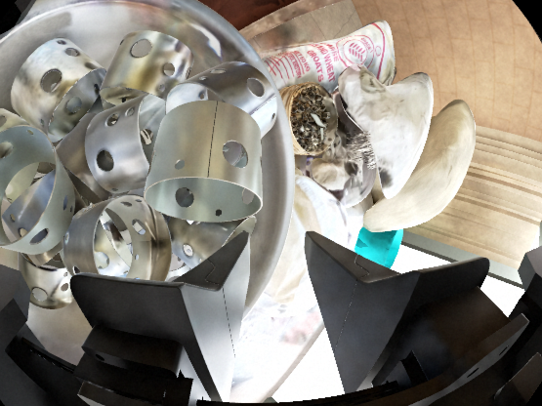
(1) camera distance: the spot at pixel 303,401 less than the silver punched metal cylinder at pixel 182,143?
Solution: Yes.
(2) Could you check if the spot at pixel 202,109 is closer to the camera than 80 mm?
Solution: No.
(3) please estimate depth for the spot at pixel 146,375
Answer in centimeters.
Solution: 3.1
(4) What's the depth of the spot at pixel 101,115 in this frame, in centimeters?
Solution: 17.6
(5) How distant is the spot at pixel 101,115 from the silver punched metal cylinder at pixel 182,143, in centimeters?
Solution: 12.8
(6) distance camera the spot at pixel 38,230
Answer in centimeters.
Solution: 10.3
